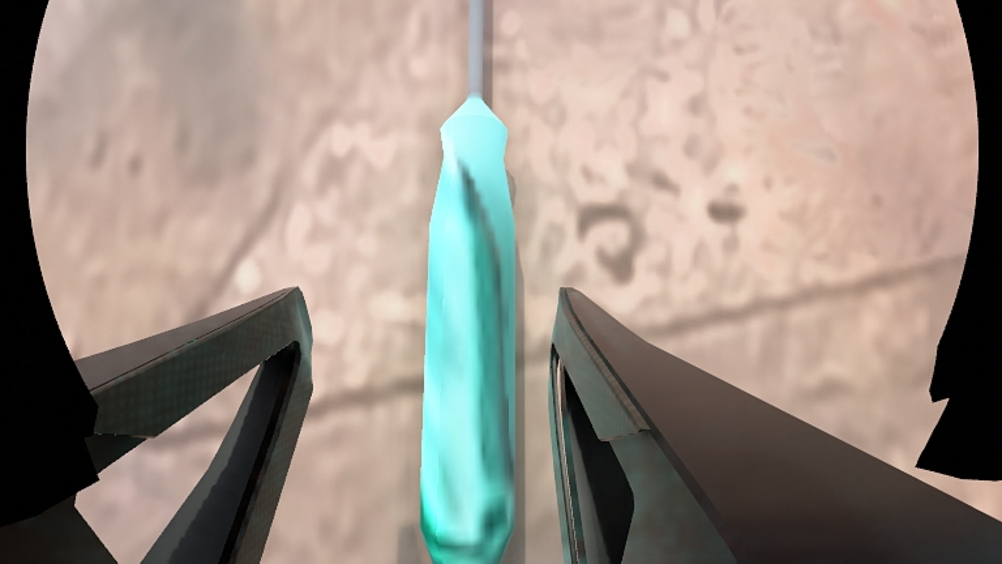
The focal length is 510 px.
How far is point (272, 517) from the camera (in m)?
0.09
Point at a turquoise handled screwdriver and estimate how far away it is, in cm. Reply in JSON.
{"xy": [461, 471], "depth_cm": 13.8}
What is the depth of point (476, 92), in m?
0.17
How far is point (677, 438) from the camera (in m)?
0.04
